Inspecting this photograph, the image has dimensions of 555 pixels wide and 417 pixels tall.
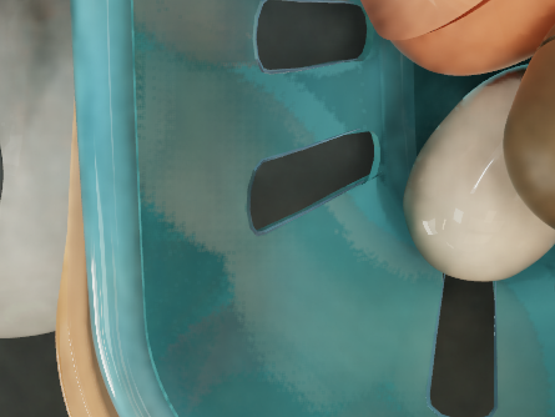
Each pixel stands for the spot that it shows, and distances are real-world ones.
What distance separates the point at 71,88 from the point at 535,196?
0.110m

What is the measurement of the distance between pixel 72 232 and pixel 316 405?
0.060 meters

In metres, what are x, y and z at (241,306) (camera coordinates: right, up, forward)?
(-0.007, -0.019, 0.176)

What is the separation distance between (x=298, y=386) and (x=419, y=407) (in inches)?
1.03

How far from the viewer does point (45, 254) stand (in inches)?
8.89

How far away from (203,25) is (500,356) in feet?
0.335

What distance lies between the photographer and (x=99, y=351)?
0.480 feet

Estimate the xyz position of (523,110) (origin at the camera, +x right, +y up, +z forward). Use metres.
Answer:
(0.050, 0.020, 0.182)

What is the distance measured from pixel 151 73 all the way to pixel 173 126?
0.012 m

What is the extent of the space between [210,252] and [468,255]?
0.261 ft

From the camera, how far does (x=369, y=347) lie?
0.199 m

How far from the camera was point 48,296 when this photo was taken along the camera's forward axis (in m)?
0.236

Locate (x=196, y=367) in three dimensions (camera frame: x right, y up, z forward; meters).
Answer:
(-0.014, -0.028, 0.158)

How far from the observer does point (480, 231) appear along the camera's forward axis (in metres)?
0.214

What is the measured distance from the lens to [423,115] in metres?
0.253

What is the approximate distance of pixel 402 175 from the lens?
10.11 inches

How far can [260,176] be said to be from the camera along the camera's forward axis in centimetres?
27.1

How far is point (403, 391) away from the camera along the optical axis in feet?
0.614
